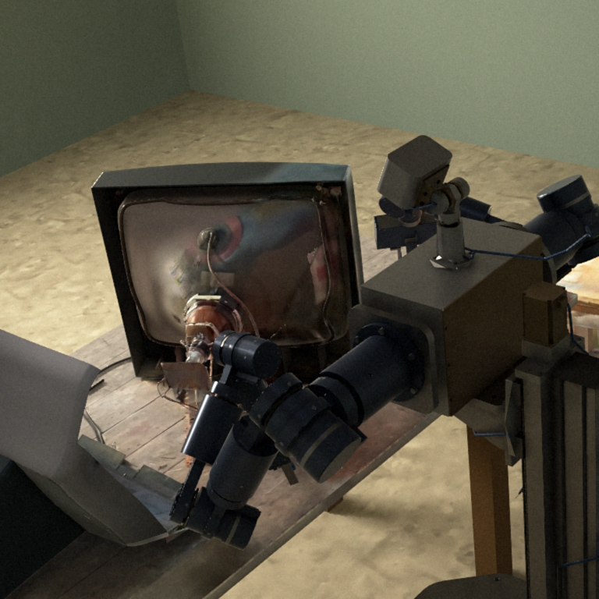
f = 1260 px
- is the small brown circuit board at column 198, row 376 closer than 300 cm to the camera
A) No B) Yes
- B) Yes
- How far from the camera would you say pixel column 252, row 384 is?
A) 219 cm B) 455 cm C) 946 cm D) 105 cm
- A) 219 cm
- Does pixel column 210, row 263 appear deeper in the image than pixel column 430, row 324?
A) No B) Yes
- B) Yes
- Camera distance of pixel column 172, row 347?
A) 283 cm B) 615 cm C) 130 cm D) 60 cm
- A) 283 cm
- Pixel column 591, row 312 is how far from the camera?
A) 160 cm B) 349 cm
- B) 349 cm
